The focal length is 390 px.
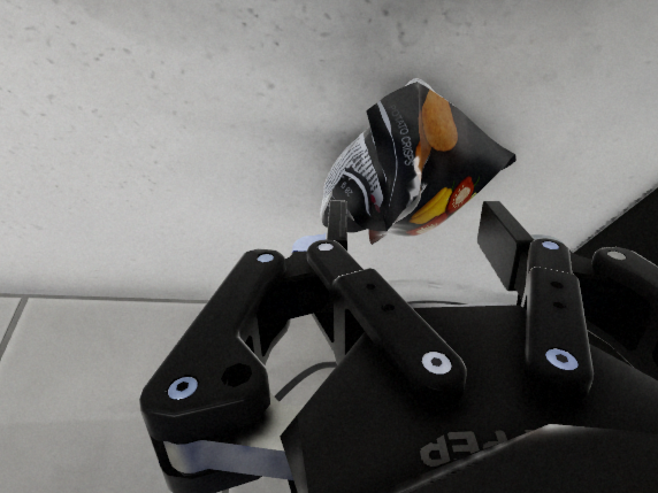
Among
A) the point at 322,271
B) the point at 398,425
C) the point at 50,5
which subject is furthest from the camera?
the point at 50,5

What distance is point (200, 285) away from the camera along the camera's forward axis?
409mm

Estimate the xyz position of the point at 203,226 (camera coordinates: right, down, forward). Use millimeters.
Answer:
(-102, -17, 326)

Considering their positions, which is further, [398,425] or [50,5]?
[50,5]

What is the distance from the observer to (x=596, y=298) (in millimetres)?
118

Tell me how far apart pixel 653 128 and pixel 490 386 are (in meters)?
0.286

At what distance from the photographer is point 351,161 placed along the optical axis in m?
0.235

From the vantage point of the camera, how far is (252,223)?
32.5 cm

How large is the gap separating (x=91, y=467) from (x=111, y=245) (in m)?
0.179

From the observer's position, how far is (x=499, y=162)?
0.833 ft

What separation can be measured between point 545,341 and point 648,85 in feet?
0.801

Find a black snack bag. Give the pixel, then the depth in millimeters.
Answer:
[407,161], 188 millimeters

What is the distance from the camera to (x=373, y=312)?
90 mm

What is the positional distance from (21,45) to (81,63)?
2.5 centimetres

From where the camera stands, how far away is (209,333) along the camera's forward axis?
9.2 cm

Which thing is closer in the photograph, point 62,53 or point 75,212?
point 62,53

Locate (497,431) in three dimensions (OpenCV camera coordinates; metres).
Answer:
(0.031, 0.033, 0.070)

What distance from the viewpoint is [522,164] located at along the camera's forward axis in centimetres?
27.9
